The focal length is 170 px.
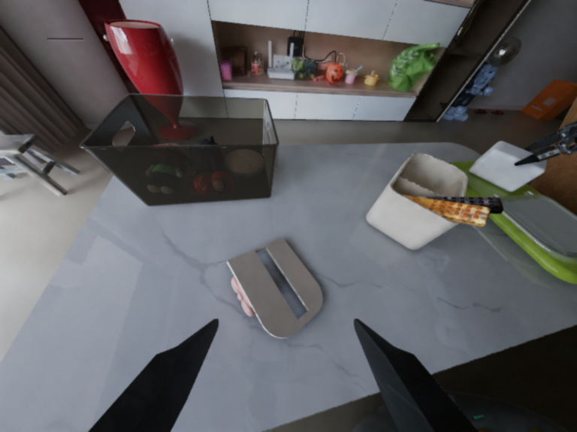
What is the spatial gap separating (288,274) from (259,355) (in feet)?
0.38

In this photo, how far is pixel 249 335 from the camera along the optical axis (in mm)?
244

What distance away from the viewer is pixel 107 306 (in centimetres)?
24.9

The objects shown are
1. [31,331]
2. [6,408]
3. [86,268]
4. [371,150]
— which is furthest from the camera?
[371,150]

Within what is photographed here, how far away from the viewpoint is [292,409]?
0.21 m

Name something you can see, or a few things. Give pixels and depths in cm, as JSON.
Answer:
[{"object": "orange remote control", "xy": [463, 213], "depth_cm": 26.9}, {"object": "smoky grey storage box", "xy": [243, 160], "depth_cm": 29.9}, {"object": "slotted plate", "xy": [264, 301], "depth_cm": 24.4}, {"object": "beige divided storage box", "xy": [428, 178], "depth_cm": 44.3}]

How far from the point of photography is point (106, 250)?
0.974 ft

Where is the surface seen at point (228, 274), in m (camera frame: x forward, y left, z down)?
(0.292, 0.104, 0.101)

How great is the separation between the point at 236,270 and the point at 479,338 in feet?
1.31

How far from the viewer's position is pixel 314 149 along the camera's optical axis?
55.3 centimetres

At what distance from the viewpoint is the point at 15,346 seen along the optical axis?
214mm

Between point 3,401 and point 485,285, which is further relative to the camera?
point 485,285

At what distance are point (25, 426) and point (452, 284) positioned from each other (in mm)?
611

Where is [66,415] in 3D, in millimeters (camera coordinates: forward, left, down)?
(186, 243, 219)

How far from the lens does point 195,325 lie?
0.25 metres

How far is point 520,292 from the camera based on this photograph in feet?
1.07

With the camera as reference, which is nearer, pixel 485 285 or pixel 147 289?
pixel 147 289

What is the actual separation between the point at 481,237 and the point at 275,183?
50.4 centimetres
